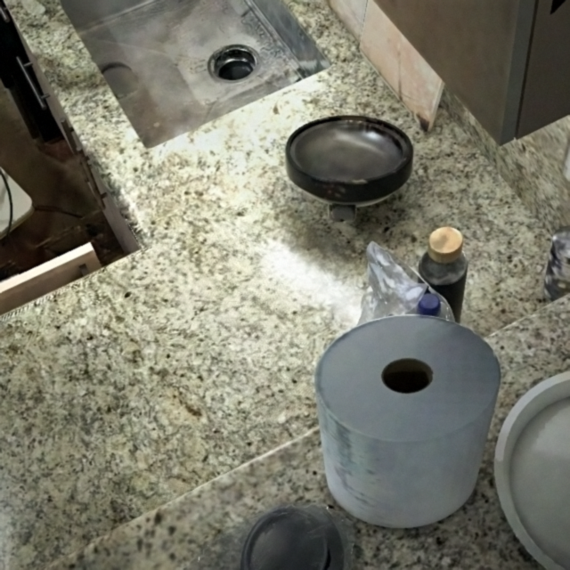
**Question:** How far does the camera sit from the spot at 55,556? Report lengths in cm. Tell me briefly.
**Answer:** 140 cm or so.

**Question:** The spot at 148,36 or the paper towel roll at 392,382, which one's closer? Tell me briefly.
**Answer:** The closer one is the paper towel roll at 392,382.

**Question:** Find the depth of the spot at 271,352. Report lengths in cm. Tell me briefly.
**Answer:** That's 154 cm.

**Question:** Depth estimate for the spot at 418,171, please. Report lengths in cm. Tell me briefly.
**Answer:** Its depth is about 170 cm.

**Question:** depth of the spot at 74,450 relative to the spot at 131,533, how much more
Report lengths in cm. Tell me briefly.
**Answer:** My estimate is 19 cm.

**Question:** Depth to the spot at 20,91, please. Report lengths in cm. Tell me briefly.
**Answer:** Estimated at 281 cm.

